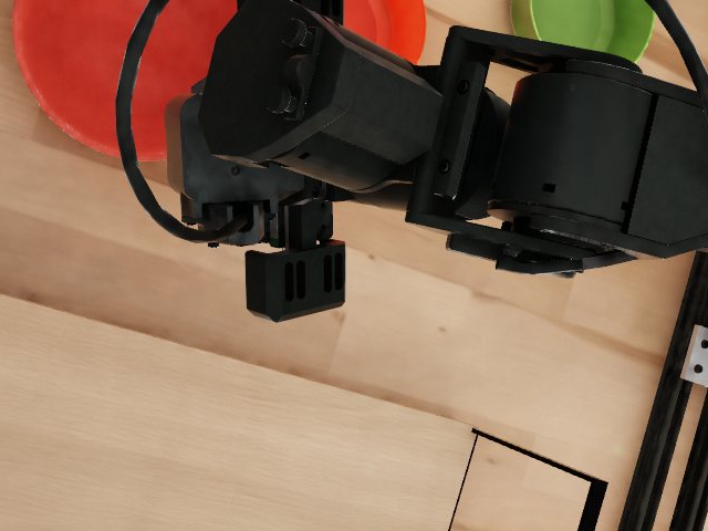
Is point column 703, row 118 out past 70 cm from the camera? Nope.
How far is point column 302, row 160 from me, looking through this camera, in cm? Approximately 32.4 cm.
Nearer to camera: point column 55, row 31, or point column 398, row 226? Point column 55, row 31.
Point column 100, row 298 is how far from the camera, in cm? Approximately 59.9 cm.
